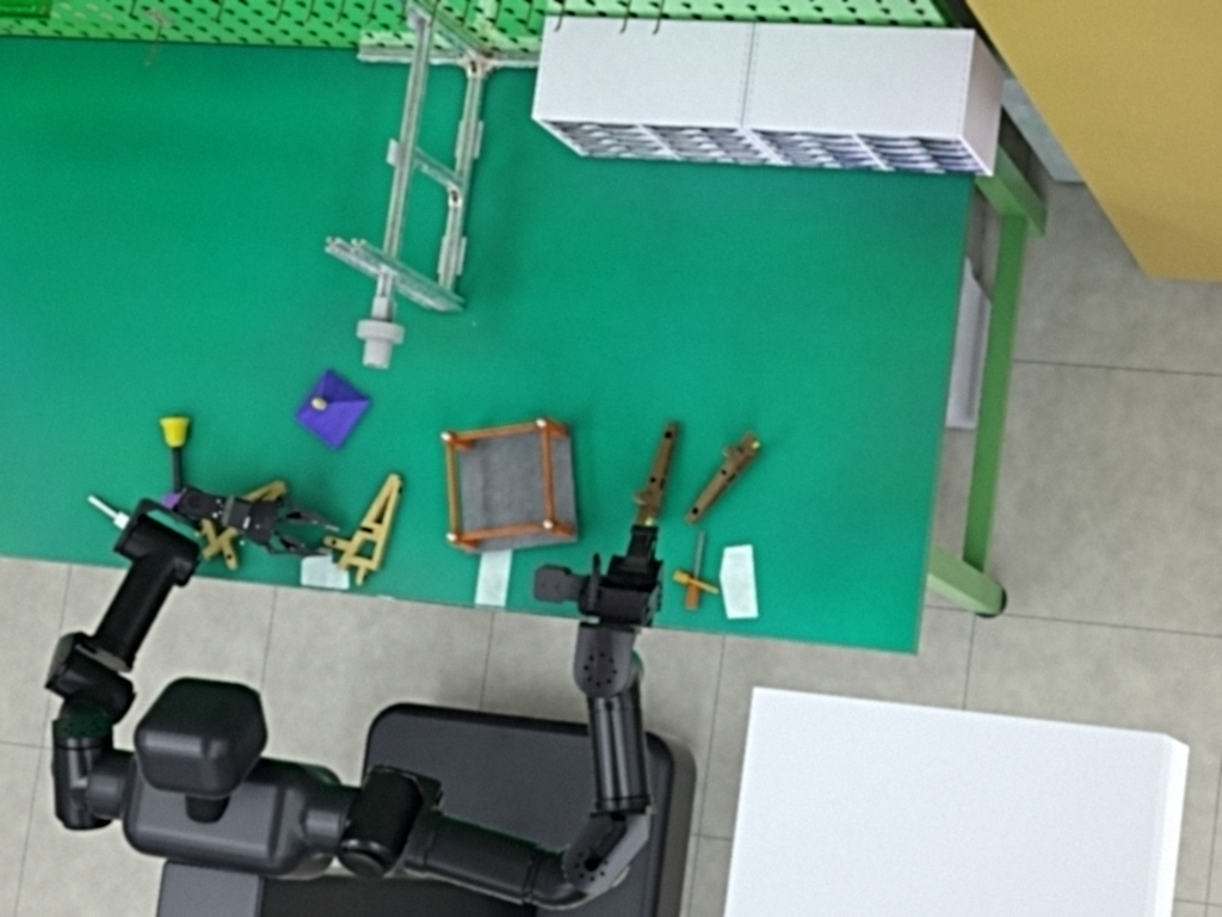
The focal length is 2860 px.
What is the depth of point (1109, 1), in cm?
346.4
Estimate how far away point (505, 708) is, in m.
5.26
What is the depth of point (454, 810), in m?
4.99
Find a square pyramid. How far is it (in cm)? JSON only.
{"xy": [333, 414], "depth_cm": 452.8}
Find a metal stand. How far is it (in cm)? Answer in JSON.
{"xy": [440, 297], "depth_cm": 443.1}
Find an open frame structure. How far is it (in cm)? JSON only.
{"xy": [537, 471], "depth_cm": 442.0}
